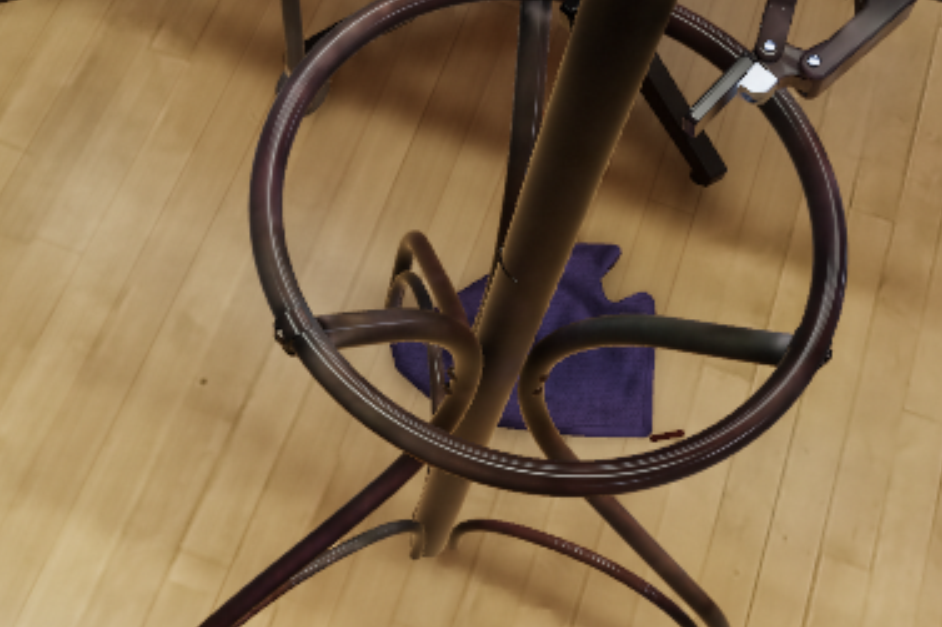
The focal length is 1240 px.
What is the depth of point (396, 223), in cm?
144.3
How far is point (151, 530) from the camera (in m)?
1.275
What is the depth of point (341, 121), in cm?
149.0
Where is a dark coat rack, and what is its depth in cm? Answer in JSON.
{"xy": [543, 203], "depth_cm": 64.0}
